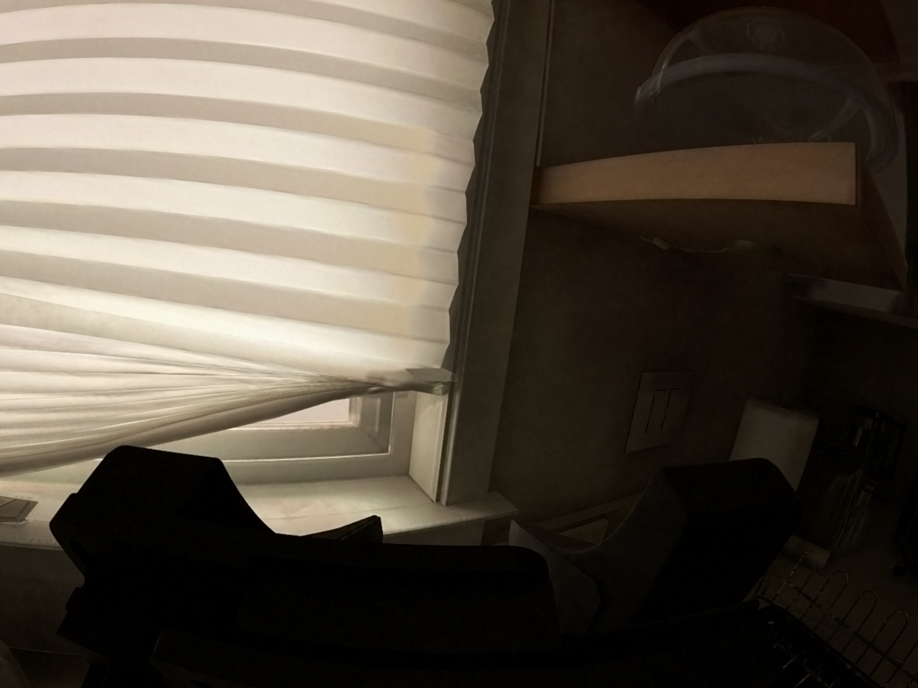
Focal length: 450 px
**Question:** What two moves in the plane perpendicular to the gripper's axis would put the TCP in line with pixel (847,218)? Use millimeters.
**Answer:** Right 249 mm; up 107 mm.

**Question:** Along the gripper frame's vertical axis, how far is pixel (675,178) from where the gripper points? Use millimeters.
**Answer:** Up 105 mm.

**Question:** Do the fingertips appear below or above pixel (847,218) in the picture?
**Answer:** Below.

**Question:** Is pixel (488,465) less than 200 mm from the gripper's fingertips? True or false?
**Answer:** False.

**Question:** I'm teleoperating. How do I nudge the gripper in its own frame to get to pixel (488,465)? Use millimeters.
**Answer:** Right 37 mm; down 204 mm; forward 252 mm.

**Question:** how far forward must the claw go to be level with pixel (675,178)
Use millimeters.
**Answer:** 204 mm.

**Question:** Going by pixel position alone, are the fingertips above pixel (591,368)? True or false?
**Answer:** False.

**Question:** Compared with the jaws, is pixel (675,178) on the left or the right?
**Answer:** Right.

